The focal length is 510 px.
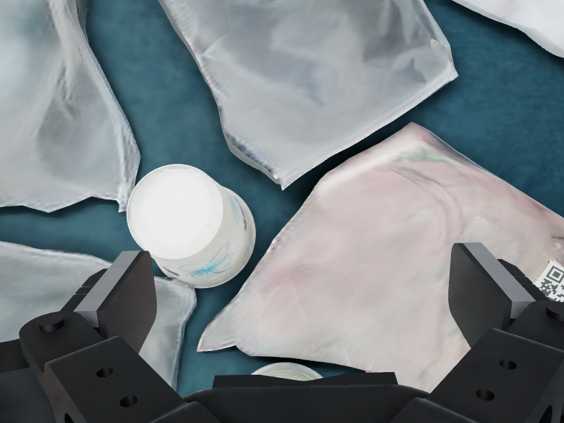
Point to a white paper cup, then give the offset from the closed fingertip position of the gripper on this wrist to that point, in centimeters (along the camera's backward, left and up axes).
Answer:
[198,215], offset (-12.5, 5.1, 1.5)

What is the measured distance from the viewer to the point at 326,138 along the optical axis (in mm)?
324

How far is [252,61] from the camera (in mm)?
340

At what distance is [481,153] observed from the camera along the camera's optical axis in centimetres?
35.9

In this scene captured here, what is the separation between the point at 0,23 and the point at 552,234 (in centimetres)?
37.1

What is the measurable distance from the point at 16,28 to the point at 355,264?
0.270m

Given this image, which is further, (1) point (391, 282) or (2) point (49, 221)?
(2) point (49, 221)

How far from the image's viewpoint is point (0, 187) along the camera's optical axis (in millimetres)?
350

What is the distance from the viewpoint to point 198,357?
13.30 inches

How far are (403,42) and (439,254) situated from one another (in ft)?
0.475

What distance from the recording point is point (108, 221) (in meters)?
0.359

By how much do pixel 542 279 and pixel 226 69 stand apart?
0.768 feet

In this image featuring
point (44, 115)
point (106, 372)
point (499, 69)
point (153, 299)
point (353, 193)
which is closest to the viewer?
point (106, 372)

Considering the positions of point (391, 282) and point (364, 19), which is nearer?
point (391, 282)

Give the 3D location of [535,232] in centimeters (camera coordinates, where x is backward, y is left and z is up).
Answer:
(-29.3, -14.6, -1.2)

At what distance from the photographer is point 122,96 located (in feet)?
1.242

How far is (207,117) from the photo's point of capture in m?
0.373

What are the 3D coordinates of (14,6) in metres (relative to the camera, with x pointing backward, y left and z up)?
(-0.346, 0.180, 0.138)
